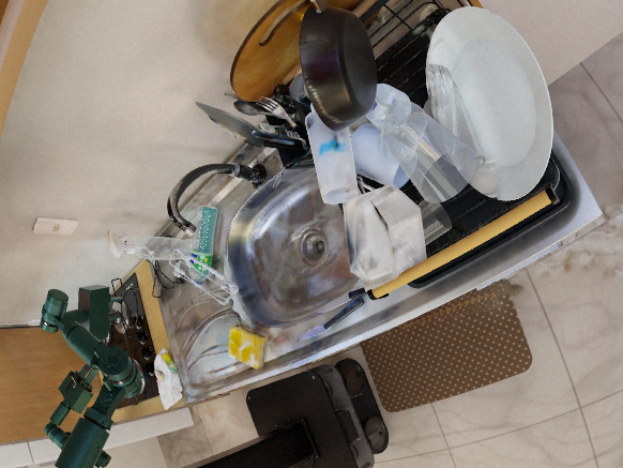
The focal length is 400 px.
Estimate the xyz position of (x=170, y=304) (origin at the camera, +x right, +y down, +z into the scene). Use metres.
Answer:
(-0.434, 0.223, 1.187)

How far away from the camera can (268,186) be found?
934 millimetres

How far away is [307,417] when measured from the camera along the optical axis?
4.705 ft

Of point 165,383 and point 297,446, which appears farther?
point 297,446

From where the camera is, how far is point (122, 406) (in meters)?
1.462

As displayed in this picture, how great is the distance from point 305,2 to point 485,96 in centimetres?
27.7

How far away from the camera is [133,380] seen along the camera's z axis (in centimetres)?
69.5

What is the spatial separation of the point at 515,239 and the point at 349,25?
0.399m

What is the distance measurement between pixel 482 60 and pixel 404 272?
29.8 centimetres

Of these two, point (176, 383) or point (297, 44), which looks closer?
point (297, 44)

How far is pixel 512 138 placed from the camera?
467mm

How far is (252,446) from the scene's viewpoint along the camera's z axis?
4.079ft

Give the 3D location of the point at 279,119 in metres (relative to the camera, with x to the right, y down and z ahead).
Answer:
(-0.060, -0.219, 0.748)

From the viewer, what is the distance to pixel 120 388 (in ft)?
2.225

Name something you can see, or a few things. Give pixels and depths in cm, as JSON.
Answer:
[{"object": "white plate", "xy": [491, 97], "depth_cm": 47.5}, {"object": "black dish drying rack", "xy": [373, 293], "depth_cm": 54.3}, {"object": "black sink faucet", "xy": [243, 171], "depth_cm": 87.3}, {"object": "whitish container", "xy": [388, 237], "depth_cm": 52.7}, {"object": "stainless sink bowl", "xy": [255, 196], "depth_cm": 95.7}, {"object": "clear cups", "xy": [428, 169], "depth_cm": 51.7}]

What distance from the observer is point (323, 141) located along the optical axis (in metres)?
0.572

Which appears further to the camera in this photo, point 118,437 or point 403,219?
point 118,437

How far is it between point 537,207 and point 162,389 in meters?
1.165
